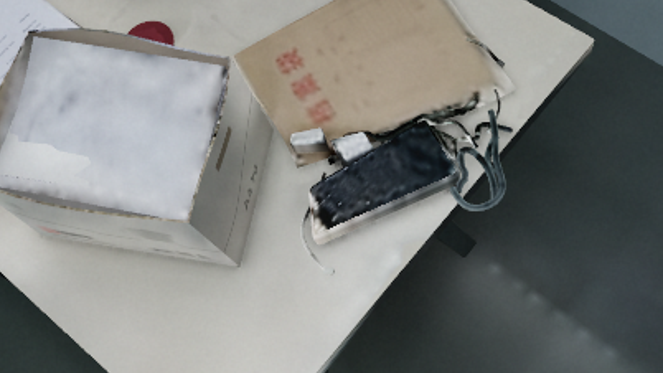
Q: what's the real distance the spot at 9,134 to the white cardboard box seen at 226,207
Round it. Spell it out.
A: one foot
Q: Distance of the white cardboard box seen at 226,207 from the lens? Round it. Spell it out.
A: four feet
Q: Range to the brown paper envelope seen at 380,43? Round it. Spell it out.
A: four feet
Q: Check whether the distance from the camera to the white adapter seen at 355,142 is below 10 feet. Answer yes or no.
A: yes
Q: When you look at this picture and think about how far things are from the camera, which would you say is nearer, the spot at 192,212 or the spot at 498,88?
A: the spot at 192,212
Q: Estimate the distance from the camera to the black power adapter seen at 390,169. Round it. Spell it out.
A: four feet
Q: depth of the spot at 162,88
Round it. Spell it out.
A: four feet
